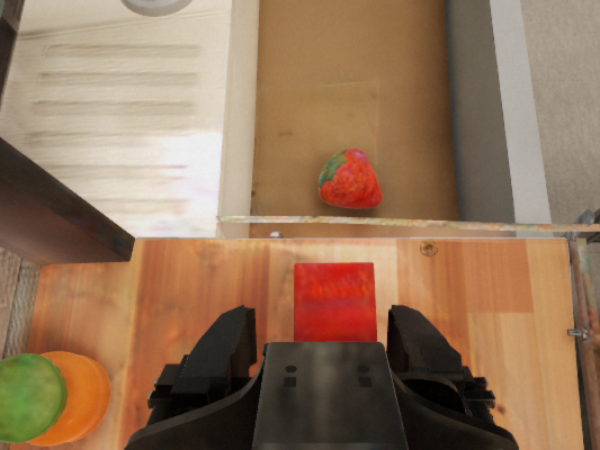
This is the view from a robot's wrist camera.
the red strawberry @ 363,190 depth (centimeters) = 34.4
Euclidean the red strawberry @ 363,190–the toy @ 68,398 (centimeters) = 20.8
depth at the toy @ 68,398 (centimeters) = 21.1
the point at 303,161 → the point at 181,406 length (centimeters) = 26.4
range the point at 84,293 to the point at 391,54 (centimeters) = 28.7
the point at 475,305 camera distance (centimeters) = 24.3
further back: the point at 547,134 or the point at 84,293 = point at 547,134
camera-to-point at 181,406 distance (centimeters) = 15.0
